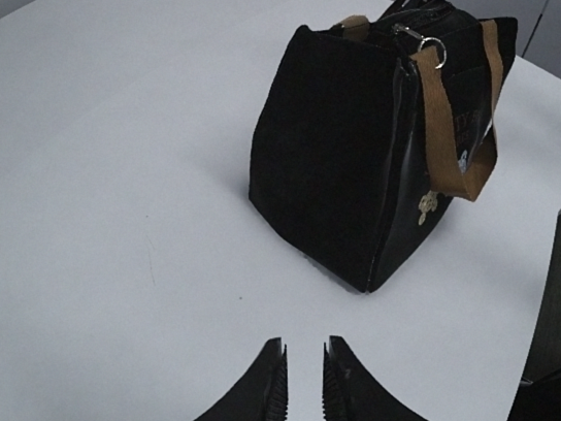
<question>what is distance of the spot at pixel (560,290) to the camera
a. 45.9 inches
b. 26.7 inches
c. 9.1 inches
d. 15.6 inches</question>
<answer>a</answer>
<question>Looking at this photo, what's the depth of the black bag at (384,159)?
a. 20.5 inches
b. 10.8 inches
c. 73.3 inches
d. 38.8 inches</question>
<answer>b</answer>
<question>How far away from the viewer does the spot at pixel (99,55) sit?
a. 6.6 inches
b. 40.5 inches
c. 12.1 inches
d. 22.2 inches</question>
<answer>d</answer>
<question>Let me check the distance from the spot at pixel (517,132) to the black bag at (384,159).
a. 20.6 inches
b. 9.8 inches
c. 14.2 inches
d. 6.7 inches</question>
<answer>c</answer>
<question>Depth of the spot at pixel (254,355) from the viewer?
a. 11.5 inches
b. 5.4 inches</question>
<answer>a</answer>
